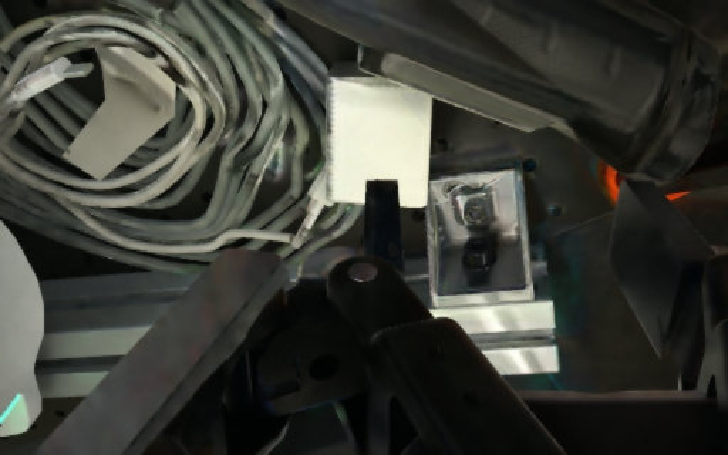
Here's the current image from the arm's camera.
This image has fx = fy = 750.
**What's the range from the camera to pixel (573, 253)?**
336 mm

**Identify the one closer to the camera: pixel (98, 391) or pixel (565, 157).**
pixel (98, 391)

**150 mm — is pixel (390, 324) closer than that to the camera?**
yes

**I need to know which of pixel (253, 169) and pixel (317, 258) is farther from the camera.**
pixel (253, 169)

**Quick one: depth of pixel (249, 188)?**
303 mm

**Next, the distance between pixel (317, 258) and pixel (565, 157).**
181 mm

**How far would I have to move to get from pixel (249, 188) to pixel (573, 253) in a straight line?**
146 mm

